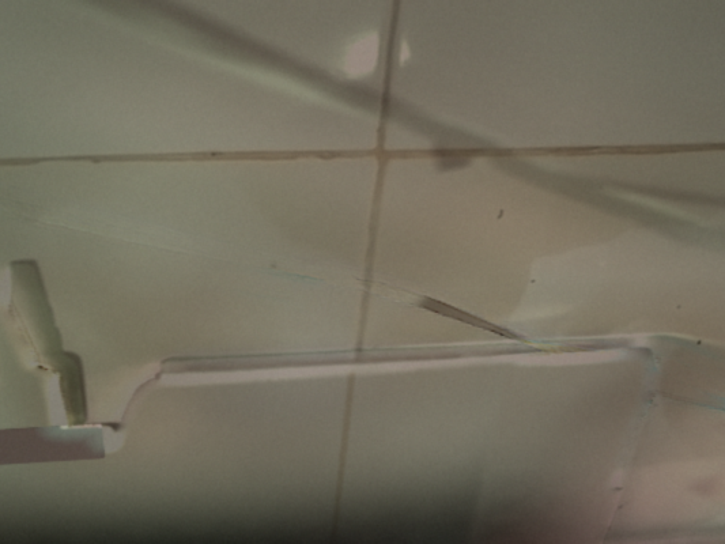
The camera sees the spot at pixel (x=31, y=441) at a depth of 0.615 m.
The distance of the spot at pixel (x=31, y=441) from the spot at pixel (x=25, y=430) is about 0.009 m.
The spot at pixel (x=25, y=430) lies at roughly 0.608 m from the camera.
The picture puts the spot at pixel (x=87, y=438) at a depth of 0.619 m.
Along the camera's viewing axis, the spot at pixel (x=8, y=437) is 0.611 m out.
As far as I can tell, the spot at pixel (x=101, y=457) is 0.632 m from the camera.
